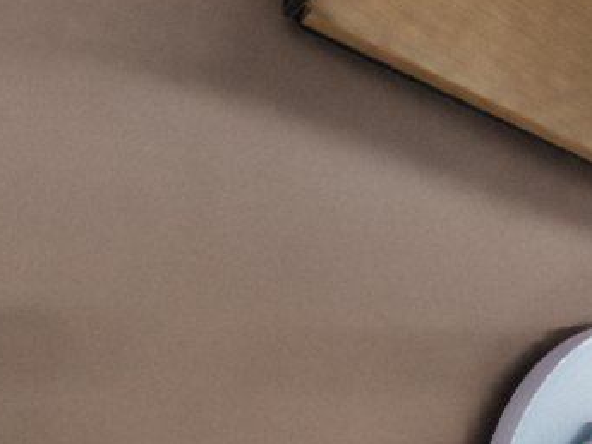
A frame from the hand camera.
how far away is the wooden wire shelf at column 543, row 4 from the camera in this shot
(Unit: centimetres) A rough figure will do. Around 23 cm.
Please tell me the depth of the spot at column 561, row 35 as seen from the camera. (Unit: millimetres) Around 234 mm.
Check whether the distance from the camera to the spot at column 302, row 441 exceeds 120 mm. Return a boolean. True
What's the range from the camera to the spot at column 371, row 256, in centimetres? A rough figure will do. Around 22 cm.
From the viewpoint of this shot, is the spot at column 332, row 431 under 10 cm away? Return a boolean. False
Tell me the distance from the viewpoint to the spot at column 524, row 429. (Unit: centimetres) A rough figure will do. Around 25 cm.
